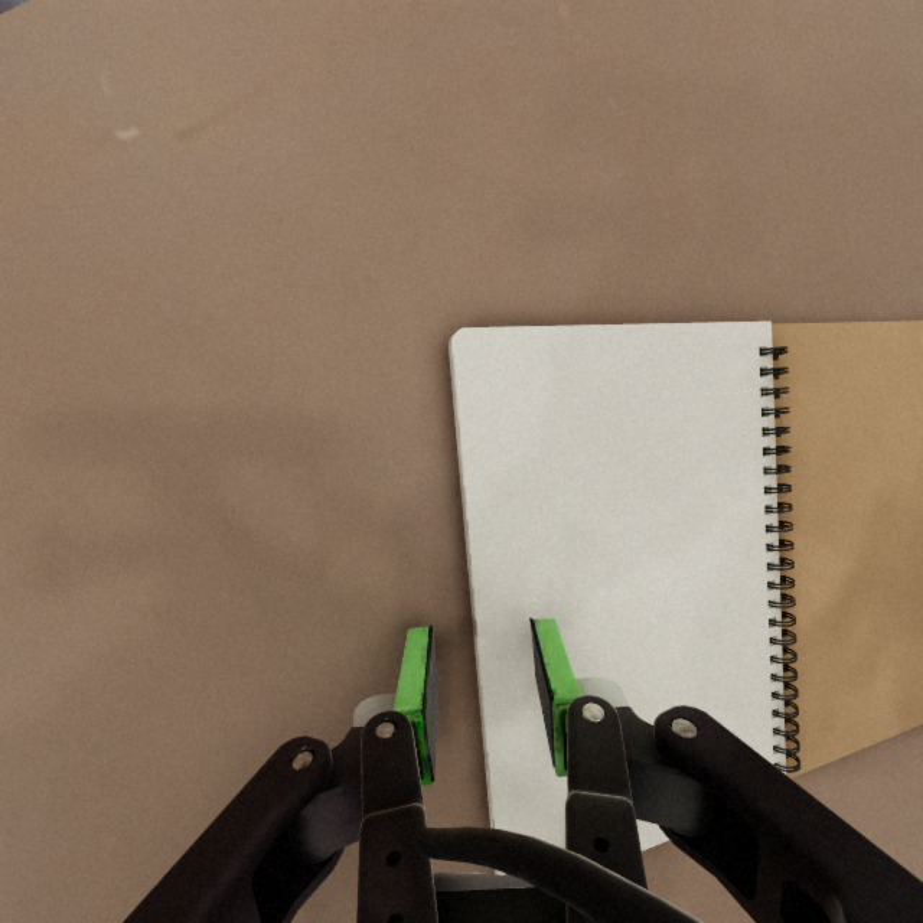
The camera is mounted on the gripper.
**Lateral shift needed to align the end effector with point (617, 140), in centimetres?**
5.2 centimetres to the right

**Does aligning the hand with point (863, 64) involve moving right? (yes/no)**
yes

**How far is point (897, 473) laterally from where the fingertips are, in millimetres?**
209 millimetres to the right

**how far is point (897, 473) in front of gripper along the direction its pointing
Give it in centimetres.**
7.9 centimetres

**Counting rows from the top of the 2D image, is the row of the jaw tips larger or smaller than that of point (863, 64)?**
larger

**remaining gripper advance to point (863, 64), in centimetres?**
10.6 centimetres

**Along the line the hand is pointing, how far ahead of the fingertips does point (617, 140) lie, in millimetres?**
60 millimetres

